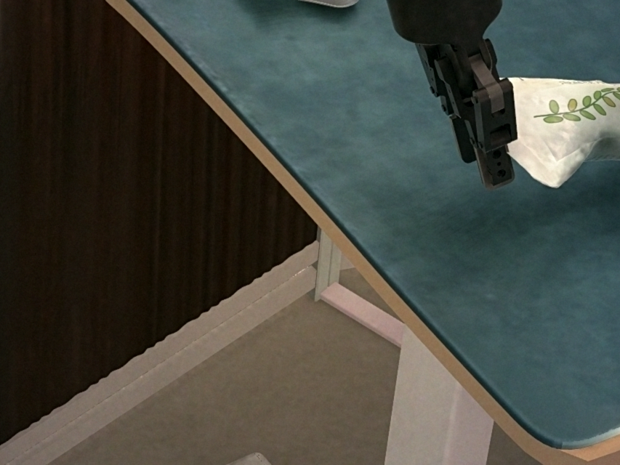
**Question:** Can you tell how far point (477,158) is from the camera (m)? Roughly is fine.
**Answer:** Roughly 1.7m.

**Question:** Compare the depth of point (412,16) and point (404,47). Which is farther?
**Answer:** Point (404,47).

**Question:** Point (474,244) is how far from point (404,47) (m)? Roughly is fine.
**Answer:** Roughly 0.2m.

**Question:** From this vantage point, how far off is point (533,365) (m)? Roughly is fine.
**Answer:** Roughly 1.7m.

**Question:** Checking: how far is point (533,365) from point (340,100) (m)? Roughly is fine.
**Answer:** Roughly 0.3m.

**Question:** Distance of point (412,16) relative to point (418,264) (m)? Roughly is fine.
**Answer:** Roughly 0.2m.

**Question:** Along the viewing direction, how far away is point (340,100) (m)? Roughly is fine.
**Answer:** Roughly 1.9m.

